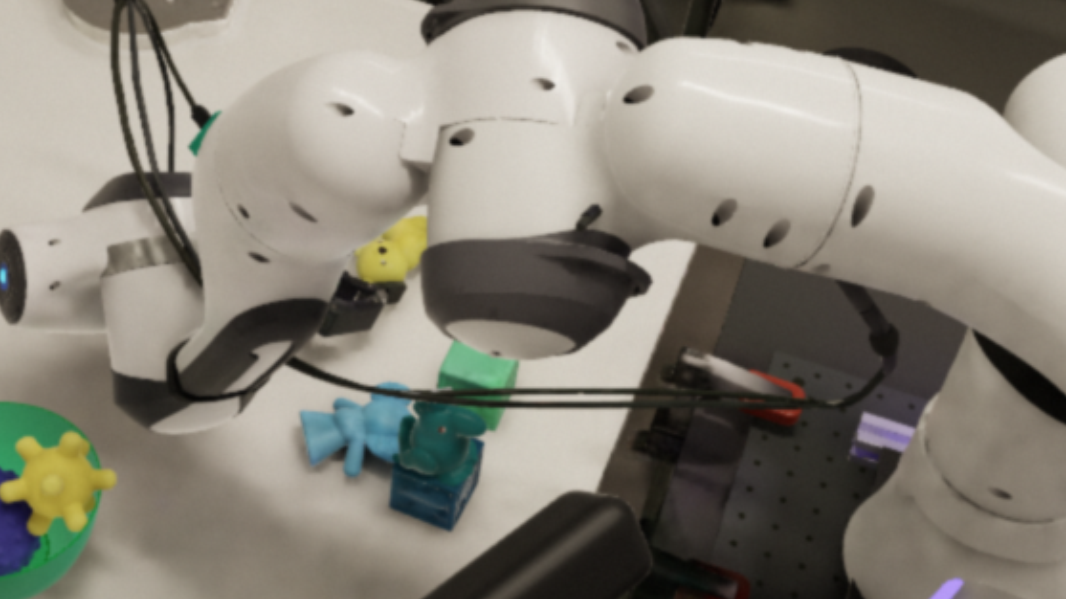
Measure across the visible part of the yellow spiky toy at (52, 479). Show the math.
True size ≈ 7.3 cm
Edge pixels: (19, 441), (87, 519)
Apparent size = √((87 − 19)² + (519 − 441)²) = 103 px
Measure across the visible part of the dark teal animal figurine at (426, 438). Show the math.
True size ≈ 6.3 cm
Edge pixels: (398, 431), (476, 451)
Apparent size = √((476 − 398)² + (451 − 431)²) = 81 px
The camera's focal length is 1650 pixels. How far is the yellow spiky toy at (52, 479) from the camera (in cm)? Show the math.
Distance from the camera = focal length × true size ÷ apparent size = 1650 × 7.3 ÷ 103 = 116.9 cm
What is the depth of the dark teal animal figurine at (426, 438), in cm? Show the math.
Distance from the camera = focal length × true size ÷ apparent size = 1650 × 6.3 ÷ 81 = 128.3 cm
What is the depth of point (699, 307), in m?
2.320
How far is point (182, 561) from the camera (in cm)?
122.7
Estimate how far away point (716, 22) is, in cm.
275.3
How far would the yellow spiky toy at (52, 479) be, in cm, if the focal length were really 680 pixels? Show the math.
Distance from the camera = focal length × true size ÷ apparent size = 680 × 7.3 ÷ 103 = 48.2 cm
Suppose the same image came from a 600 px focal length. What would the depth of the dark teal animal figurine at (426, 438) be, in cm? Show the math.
Distance from the camera = focal length × true size ÷ apparent size = 600 × 6.3 ÷ 81 = 46.7 cm
